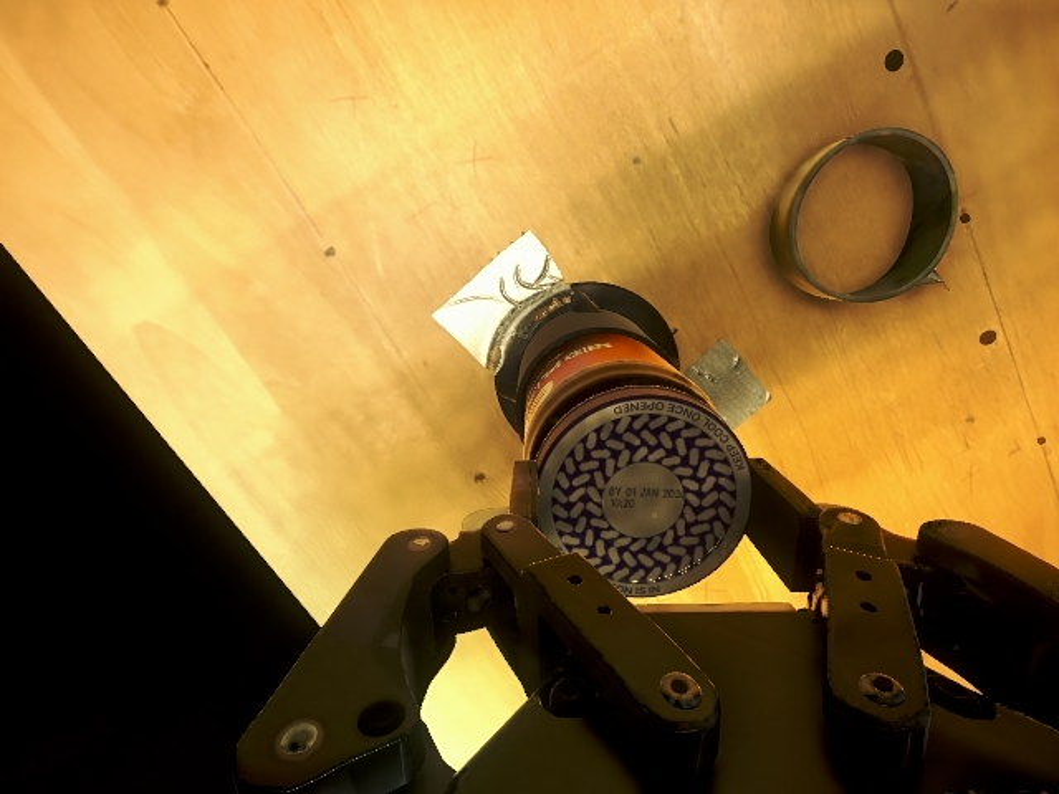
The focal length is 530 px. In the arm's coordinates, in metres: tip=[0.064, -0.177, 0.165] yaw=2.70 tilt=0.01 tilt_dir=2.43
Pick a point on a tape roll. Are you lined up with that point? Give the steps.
Tape roll: pixel (927, 209)
Where the gripper would land: (591, 390)
Offset right in the picture ≈ 0.174 m
Offset up in the picture ≈ 0.089 m
Picture right, in the arm's axes = (cos(yaw), sin(yaw)) = (cos(2.70), sin(2.70)) = (-0.904, 0.427)
Picture up, in the arm's axes = (-sin(yaw), cos(yaw)) = (-0.427, -0.904)
Move = offset right × picture right + offset up × picture up = 0.174 × (-0.904, 0.427) + 0.089 × (-0.427, -0.904) = (-0.195, -0.006) m
Goal = tip + move = (0.064, -0.177) + (-0.195, -0.006) = (-0.131, -0.183) m
Distance to move = √((-0.195)² + (-0.006)²) = 0.195 m
Lined up (within 0.02 m)? 0.195 ≥ 0.02, so no
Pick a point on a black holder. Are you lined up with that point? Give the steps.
Black holder: pixel (627, 308)
Where the gripper would land: (591, 390)
Offset right in the picture ≈ 0.022 m
Offset up in the picture ≈ 0.040 m
Picture right, in the arm's axes = (cos(yaw), sin(yaw)) = (cos(2.70), sin(2.70)) = (-0.904, 0.427)
Picture up, in the arm's axes = (-sin(yaw), cos(yaw)) = (-0.427, -0.904)
Move = offset right × picture right + offset up × picture up = 0.022 × (-0.904, 0.427) + 0.040 × (-0.427, -0.904) = (-0.037, -0.027) m
Goal = tip + move = (0.064, -0.177) + (-0.037, -0.027) = (0.027, -0.204) m
Distance to move = √((-0.037)² + (-0.027)²) = 0.046 m
Lined up (within 0.02 m)? 0.046 ≥ 0.02, so no
